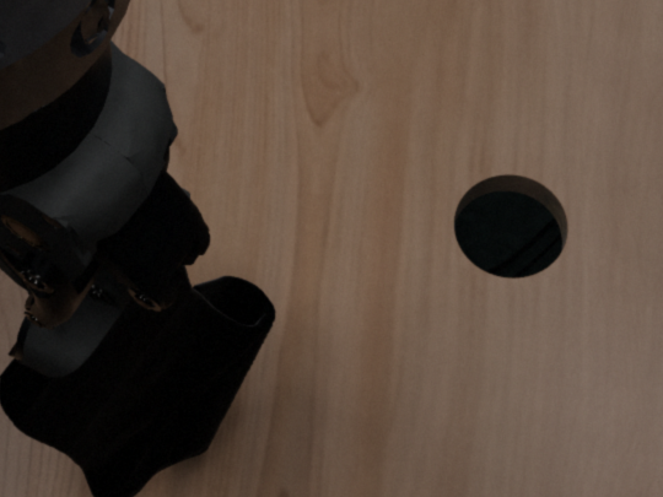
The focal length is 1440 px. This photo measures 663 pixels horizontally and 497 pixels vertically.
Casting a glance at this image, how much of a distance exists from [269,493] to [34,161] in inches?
13.36

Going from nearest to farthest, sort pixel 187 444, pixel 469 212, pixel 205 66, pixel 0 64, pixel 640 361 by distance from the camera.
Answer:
pixel 0 64
pixel 187 444
pixel 640 361
pixel 205 66
pixel 469 212

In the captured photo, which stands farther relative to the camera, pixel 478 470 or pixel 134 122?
pixel 478 470

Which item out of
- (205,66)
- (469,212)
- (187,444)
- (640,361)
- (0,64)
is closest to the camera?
(0,64)

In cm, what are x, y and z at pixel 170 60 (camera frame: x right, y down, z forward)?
(-7.6, -8.8, 67.4)

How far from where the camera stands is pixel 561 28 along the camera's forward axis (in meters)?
0.679

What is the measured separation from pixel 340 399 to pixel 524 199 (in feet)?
2.509

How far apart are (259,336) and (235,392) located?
28 millimetres

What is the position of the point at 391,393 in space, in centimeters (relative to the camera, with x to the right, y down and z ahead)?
(2.5, 6.1, 60.9)

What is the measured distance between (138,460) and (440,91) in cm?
22.7

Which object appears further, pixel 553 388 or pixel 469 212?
pixel 469 212

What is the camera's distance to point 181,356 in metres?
0.541

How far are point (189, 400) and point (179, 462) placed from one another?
37mm

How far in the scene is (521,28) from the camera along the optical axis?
2.228ft

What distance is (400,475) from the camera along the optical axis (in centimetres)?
59.5

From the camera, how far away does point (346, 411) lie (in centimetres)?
60.6

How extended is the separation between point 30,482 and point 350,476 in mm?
133

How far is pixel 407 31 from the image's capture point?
2.228 ft

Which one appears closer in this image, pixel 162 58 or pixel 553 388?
pixel 553 388

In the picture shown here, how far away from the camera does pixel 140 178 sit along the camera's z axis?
0.958 ft

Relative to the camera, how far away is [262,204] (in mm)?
644

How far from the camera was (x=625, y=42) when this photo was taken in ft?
2.216

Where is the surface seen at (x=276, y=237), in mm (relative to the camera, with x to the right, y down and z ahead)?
(-24, -5, 638)
